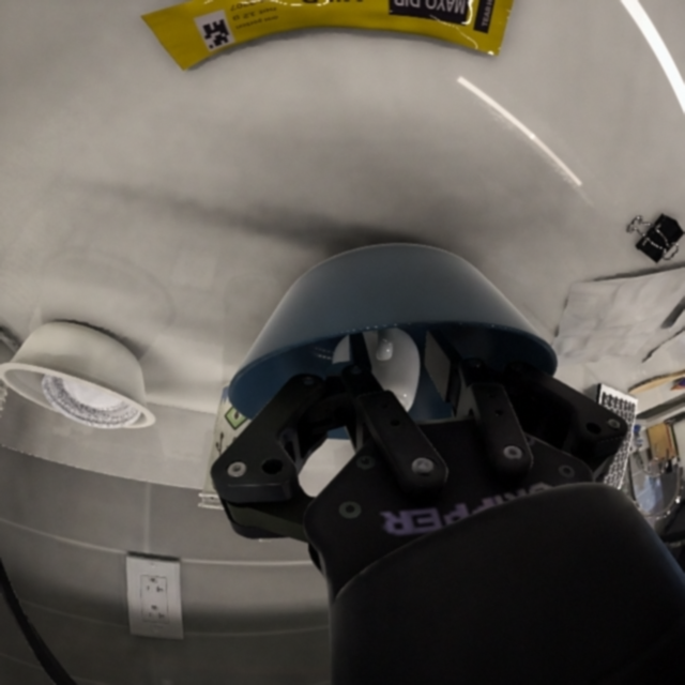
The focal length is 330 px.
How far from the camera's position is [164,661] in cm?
24.2

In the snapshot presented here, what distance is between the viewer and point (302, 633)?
341 mm

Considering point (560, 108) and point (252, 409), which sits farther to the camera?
point (252, 409)

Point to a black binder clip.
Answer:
[664, 230]

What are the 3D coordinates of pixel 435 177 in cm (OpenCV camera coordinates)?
(3.9, -6.9, 12.4)

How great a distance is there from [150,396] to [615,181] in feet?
1.55

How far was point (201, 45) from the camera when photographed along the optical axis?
0.223 ft

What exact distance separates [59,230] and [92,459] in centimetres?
32.1

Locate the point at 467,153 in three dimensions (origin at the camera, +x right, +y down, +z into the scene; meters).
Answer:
(0.050, -0.076, 0.112)

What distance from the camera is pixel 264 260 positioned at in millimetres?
168

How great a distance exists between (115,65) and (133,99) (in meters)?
0.02

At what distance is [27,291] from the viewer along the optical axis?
16.6 centimetres

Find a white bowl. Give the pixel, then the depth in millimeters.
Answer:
[111,363], 209 millimeters

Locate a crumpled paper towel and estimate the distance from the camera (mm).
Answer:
[623, 318], 216 mm

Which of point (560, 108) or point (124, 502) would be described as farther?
point (124, 502)

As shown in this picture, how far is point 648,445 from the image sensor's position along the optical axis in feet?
3.87

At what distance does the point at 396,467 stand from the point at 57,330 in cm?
25.6

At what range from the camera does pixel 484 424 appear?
89mm

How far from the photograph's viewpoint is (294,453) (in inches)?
4.21

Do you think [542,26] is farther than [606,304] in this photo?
No
